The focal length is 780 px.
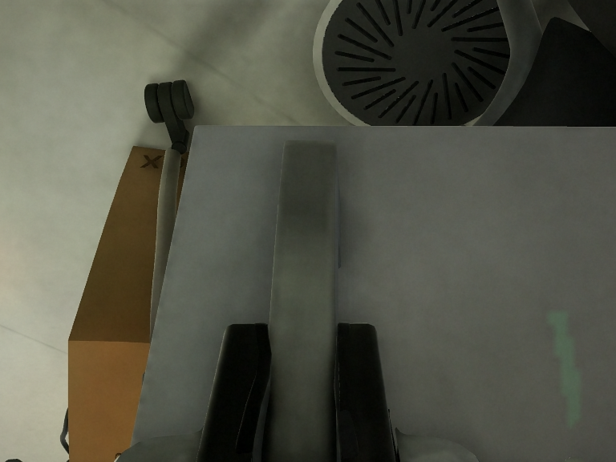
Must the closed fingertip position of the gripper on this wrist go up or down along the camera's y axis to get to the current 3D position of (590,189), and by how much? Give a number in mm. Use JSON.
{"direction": "up", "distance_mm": 34}

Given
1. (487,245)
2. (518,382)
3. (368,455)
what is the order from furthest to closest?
(487,245) → (518,382) → (368,455)

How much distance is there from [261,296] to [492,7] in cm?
75.0

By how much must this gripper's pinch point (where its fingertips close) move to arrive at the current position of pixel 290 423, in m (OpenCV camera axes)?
(-0.002, 0.004, -0.020)

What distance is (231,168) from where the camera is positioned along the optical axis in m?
0.20

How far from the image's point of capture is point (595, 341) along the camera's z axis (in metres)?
0.16

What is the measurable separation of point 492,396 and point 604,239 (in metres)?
0.06

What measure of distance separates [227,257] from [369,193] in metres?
0.04

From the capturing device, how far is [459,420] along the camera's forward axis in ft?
0.48

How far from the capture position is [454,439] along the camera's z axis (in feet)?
0.47

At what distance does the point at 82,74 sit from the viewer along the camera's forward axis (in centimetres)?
91.6

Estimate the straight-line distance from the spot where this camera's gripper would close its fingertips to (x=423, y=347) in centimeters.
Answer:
3.4

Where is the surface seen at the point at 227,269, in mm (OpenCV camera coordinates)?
(-18, 9, 175)

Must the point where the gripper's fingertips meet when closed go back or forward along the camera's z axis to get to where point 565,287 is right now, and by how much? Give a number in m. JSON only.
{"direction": "forward", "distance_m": 0.035}

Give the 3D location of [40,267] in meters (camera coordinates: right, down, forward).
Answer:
(-0.389, 0.053, 1.147)

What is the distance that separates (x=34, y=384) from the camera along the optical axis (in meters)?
1.35

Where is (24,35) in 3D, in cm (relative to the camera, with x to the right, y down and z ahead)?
(-31.7, -21.9, 88.2)

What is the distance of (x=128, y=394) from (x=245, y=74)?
383 millimetres

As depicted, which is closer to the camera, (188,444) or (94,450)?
(188,444)

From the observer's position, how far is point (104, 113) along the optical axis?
37.56 inches

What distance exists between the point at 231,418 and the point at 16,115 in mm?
934

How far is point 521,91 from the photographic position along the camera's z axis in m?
0.41

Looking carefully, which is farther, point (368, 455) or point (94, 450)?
point (94, 450)

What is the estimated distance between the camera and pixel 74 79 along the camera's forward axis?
3.022ft

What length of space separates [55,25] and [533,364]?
827 millimetres

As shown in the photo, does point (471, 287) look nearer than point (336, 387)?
No

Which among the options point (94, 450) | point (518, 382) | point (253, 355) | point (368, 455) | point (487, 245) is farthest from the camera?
point (94, 450)
